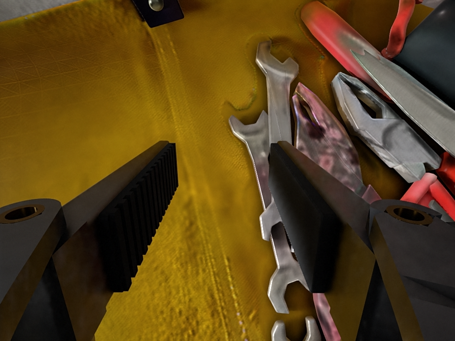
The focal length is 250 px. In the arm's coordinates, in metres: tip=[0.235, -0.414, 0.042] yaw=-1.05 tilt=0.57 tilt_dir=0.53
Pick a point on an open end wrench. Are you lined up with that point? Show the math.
Open end wrench: at (261, 152)
Going straight down, the gripper lands at: (225, 183)
Error right in the picture ≈ 0.023 m
Error up in the picture ≈ 0.019 m
Picture right, in the arm's axes = (cos(yaw), sin(yaw)) = (cos(-1.05), sin(-1.05)) = (0.498, -0.867)
Picture up, in the arm's axes = (-sin(yaw), cos(yaw)) = (0.867, 0.498)
Move = error right × picture right + error up × picture up = 0.023 × (0.498, -0.867) + 0.019 × (0.867, 0.498) = (0.028, -0.010) m
Goal = tip + move = (0.235, -0.414) + (0.028, -0.010) = (0.263, -0.424) m
Length of the move = √(0.028² + (-0.010)²) = 0.030 m
Lined up (within 0.02 m)? 0.030 ≥ 0.02, so no
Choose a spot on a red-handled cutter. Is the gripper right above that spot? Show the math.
Red-handled cutter: at (407, 156)
Going straight down, the gripper lands at: (225, 183)
Error right in the picture ≈ 0.111 m
Error up in the picture ≈ 0.015 m
Picture right, in the arm's axes = (cos(yaw), sin(yaw)) = (cos(-1.05), sin(-1.05)) = (0.498, -0.867)
Picture up, in the arm's axes = (-sin(yaw), cos(yaw)) = (0.867, 0.498)
Move = error right × picture right + error up × picture up = 0.111 × (0.498, -0.867) + 0.015 × (0.867, 0.498) = (0.068, -0.089) m
Goal = tip + move = (0.235, -0.414) + (0.068, -0.089) = (0.303, -0.503) m
Length of the move = √(0.068² + (-0.089)²) = 0.112 m
Lined up (within 0.02 m)? 0.112 ≥ 0.02, so no
